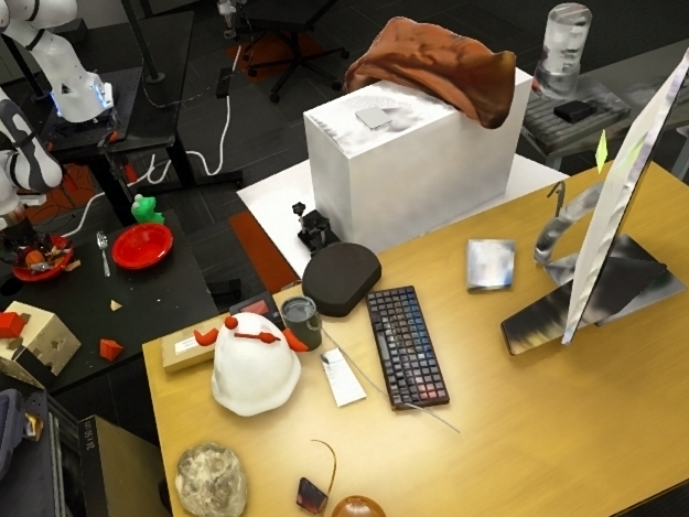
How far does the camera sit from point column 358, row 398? 113.6 cm
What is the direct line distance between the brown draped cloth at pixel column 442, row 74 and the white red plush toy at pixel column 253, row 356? 82.8 cm
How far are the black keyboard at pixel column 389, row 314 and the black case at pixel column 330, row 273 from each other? 18.2 cm
